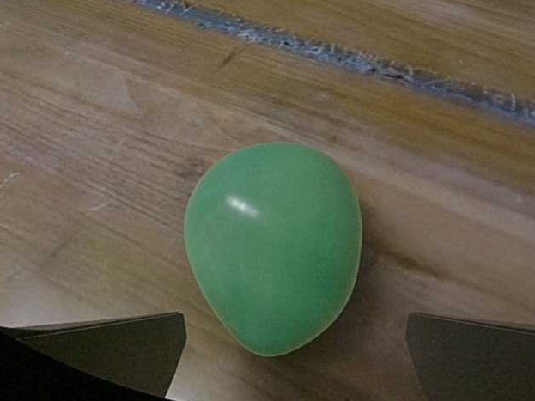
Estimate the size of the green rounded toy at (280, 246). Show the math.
Real size ≈ 6.9 cm
Endpoints: (233, 151), (323, 331)
Size in pixels = √((323 - 233)² + (331 - 151)²) = 201 px
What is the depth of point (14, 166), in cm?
20.4
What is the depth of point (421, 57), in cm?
25.1
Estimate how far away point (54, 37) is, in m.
0.268
